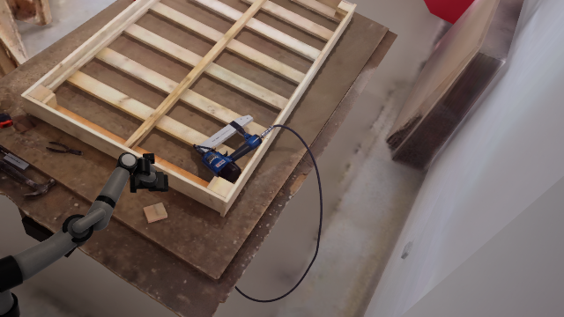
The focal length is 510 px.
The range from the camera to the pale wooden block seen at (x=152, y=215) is 216 centimetres.
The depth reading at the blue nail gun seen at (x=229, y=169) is 224 centimetres.
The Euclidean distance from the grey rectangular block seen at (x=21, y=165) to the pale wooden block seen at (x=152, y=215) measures 61 centimetres.
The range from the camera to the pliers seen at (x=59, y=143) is 227 centimetres.
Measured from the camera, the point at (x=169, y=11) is 292 centimetres away.
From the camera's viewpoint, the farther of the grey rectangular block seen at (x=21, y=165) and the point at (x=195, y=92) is the point at (x=195, y=92).
